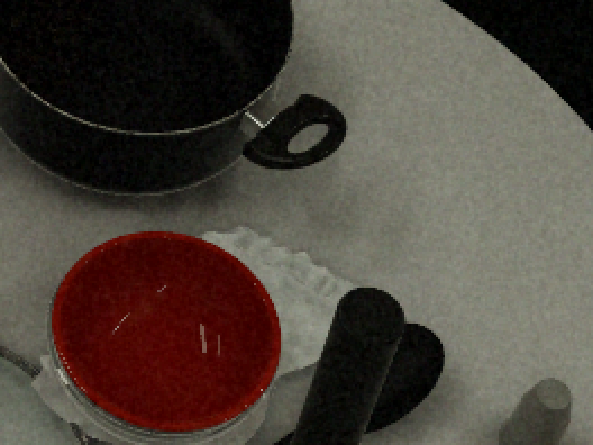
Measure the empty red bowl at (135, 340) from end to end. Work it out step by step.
Physical size ≈ 16.4 cm
Edge pixels: (52, 331), (280, 331)
Size in pixels = 280 - 52 = 228 px
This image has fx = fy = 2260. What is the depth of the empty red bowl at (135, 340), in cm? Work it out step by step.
Depth = focal length * physical size / size in pixels = 2260 * 16.4 / 228 = 162.6 cm
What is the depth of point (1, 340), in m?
1.662
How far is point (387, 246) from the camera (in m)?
1.744
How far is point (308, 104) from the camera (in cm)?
169.5
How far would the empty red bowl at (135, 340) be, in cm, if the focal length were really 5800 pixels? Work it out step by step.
Depth = focal length * physical size / size in pixels = 5800 * 16.4 / 228 = 417.2 cm
